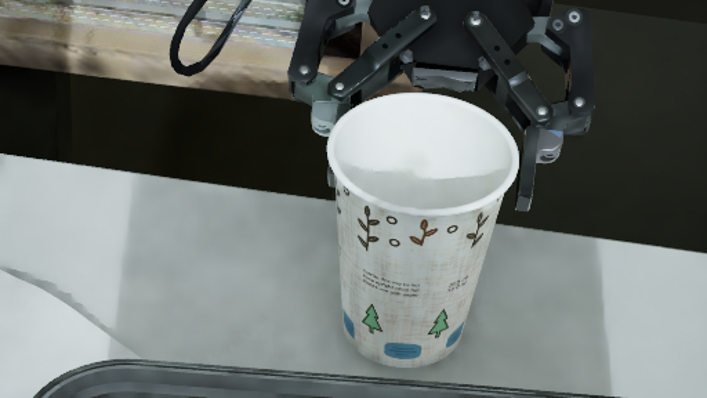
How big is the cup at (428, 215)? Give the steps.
Real size ≈ 13.1 cm
Opposite edges: (417, 92), (441, 359)
Apparent size = √((441 - 417)² + (359 - 92)²) = 268 px
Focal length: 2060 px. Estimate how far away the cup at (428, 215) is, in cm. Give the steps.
Depth = focal length · real size / apparent size = 2060 · 13.1 / 268 = 100.7 cm
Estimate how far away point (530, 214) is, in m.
2.448
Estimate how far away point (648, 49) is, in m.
2.724
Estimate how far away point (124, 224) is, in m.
1.069
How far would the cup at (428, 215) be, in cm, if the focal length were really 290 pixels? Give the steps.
Depth = focal length · real size / apparent size = 290 · 13.1 / 268 = 14.2 cm
